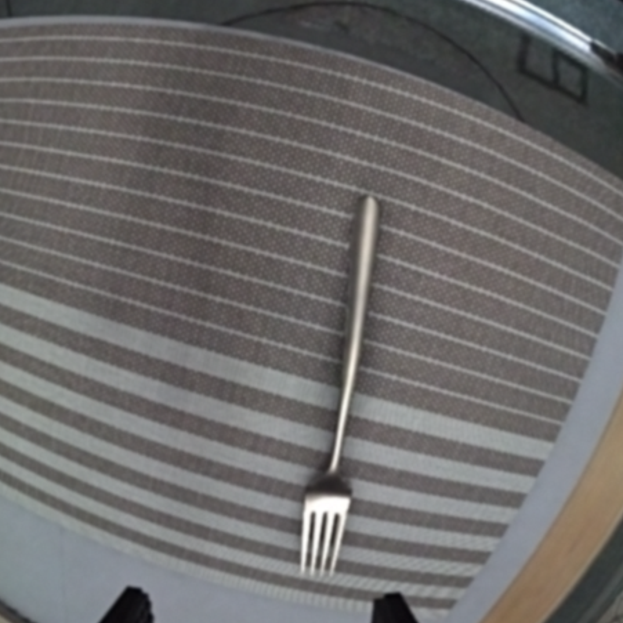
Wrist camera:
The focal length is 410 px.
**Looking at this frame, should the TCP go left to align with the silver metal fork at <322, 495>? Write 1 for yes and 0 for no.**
0

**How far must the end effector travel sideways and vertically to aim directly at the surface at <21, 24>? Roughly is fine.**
6 inches left, 10 inches up.

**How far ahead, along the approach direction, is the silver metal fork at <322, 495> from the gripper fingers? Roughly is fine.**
4 inches.

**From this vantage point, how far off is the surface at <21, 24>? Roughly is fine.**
6 inches.

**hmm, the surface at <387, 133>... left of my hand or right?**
Right.

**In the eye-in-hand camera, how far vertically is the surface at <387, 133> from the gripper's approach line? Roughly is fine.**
7 inches up.

